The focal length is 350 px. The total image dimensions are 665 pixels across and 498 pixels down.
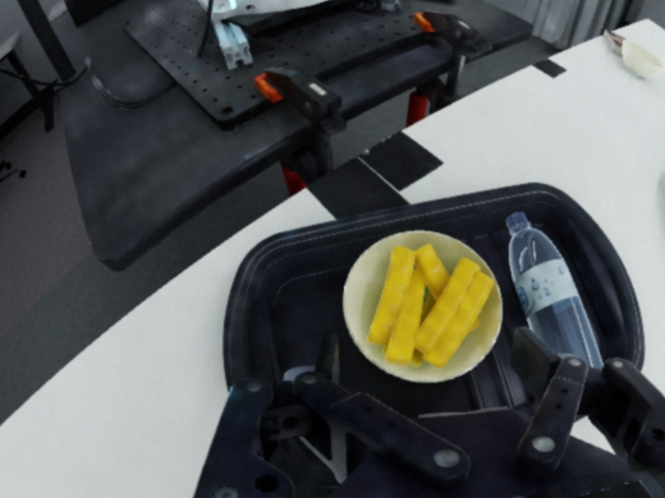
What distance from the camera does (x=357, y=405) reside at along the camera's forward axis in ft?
0.292

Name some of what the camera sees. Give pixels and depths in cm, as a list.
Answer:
- toy chip [436, 275]: 17.7 cm

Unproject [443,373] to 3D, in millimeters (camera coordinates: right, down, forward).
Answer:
(54, 61, 157)

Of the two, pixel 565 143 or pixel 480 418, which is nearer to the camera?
pixel 480 418

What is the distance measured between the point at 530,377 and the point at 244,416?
0.119m

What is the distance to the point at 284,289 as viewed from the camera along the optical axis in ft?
0.707

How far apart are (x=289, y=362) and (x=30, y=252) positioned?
6.052 feet

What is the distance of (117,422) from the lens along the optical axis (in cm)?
17.9

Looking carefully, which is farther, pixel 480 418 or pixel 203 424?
pixel 203 424

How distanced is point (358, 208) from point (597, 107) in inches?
13.12

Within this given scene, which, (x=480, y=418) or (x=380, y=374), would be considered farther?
(x=380, y=374)

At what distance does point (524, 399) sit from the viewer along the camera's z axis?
0.168 m

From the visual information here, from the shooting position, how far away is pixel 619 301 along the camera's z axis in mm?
170

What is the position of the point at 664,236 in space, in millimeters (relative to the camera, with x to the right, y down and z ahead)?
(302, -16, 214)

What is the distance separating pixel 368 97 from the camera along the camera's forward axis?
0.291 metres

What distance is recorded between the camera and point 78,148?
0.966ft

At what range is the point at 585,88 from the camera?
0.325 m

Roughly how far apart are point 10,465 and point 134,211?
0.247 metres
